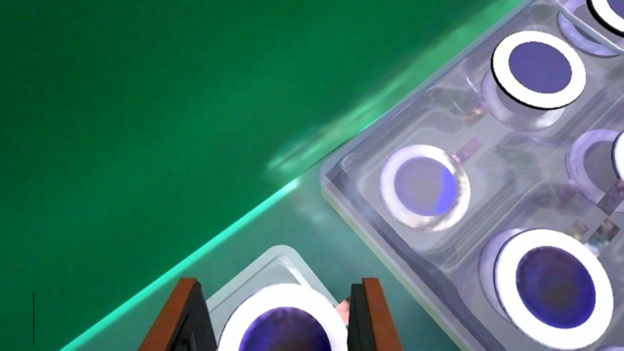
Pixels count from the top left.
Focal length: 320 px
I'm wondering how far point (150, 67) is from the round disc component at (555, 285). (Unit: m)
roughly 0.221 meters
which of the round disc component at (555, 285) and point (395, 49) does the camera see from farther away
point (395, 49)
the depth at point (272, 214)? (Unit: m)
roughly 0.158 meters
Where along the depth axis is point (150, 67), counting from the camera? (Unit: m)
roughly 0.185 meters
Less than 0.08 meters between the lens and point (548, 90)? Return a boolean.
false
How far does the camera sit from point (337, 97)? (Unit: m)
roughly 0.179 meters
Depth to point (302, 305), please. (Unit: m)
roughly 0.102 meters
